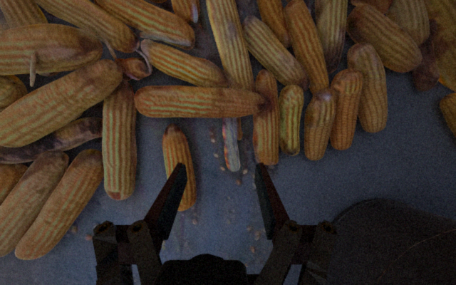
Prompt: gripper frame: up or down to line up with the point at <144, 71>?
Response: up

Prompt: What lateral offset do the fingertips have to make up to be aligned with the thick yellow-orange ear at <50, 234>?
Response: left by 10.8 inches

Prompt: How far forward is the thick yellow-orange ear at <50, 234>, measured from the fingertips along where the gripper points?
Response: 1.0 inches

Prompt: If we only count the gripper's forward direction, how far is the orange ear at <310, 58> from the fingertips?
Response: 7.6 inches

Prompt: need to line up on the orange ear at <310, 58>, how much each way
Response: right by 6.0 inches / up by 3.8 inches

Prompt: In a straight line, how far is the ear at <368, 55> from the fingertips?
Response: 13.3 inches

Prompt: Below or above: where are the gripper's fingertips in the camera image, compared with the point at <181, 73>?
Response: below

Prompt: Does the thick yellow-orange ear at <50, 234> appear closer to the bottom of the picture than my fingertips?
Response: yes

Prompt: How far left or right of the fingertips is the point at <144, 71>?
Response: left by 5.4 inches

